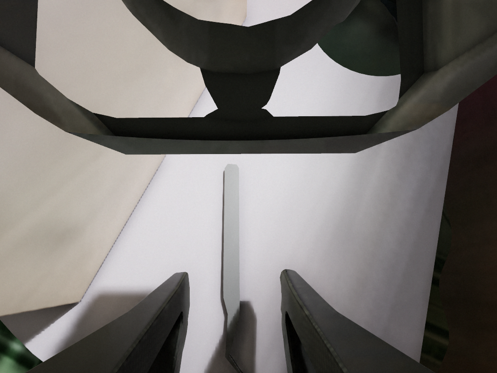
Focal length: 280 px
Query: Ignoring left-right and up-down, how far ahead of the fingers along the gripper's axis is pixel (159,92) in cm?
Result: Approx. 4.8 cm
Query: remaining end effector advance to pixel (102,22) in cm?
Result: Approx. 0.8 cm
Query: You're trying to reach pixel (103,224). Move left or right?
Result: Left
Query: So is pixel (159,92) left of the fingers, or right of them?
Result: Left
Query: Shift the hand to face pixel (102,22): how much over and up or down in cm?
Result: 3.8 cm left and 8.9 cm up
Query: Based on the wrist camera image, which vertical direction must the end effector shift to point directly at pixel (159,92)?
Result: Up
